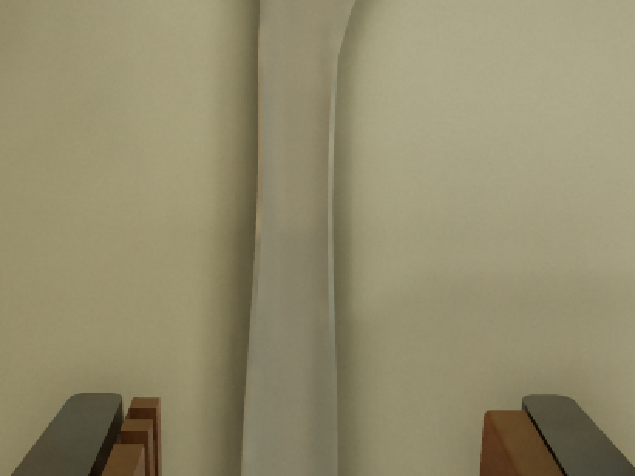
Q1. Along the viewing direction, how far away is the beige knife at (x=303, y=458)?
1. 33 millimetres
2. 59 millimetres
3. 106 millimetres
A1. 3

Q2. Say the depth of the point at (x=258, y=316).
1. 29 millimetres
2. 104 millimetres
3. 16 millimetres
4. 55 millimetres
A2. 2

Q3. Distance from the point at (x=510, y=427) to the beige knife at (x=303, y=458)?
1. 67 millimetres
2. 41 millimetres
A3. 2

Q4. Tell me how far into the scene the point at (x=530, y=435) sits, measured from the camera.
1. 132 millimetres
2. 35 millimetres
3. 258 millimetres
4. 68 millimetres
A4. 4

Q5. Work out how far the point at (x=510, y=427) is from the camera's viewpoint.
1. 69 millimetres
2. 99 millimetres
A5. 1

